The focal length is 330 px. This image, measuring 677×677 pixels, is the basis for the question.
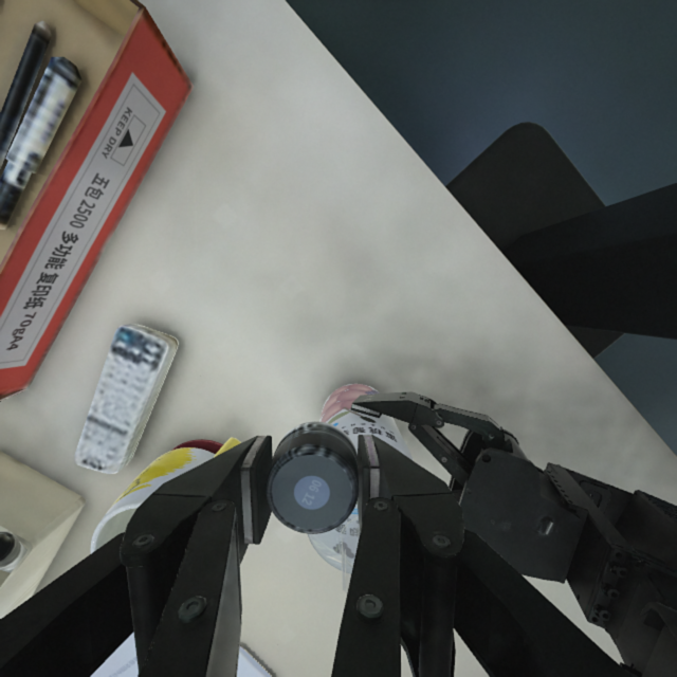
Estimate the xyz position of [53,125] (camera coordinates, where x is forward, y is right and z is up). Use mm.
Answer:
(276, -239, 179)

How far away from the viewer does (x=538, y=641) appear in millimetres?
52

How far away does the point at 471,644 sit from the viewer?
0.214 feet

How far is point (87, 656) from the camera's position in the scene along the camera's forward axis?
0.202 ft

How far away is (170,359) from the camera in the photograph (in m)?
0.301

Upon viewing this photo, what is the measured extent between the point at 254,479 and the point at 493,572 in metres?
0.066

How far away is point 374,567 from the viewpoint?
58 millimetres

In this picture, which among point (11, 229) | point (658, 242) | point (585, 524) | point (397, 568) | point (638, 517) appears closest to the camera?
point (397, 568)

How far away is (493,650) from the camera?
2.42 inches

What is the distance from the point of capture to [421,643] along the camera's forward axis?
0.213 ft

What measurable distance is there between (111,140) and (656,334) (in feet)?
2.151

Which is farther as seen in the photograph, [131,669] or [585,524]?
[131,669]

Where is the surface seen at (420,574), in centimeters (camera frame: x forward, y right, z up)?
(7.1, 1.8, -5.1)

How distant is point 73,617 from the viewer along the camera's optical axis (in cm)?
6.1

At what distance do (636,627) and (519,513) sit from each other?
5.9 cm

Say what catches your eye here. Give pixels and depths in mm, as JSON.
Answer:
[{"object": "black pen", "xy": [28, 65], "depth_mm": 271}, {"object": "thick pen", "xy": [39, 111], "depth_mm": 267}, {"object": "white remote control", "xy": [128, 412], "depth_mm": 296}]

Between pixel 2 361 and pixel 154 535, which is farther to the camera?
pixel 2 361

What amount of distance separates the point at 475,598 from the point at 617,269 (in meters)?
0.506
